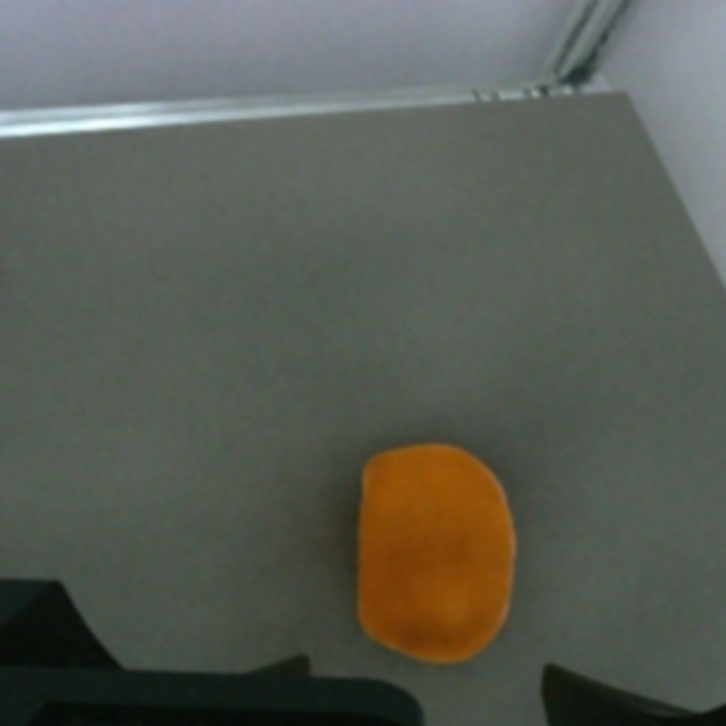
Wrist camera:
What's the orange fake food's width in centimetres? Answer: 5.8
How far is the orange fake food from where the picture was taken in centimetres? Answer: 17.2
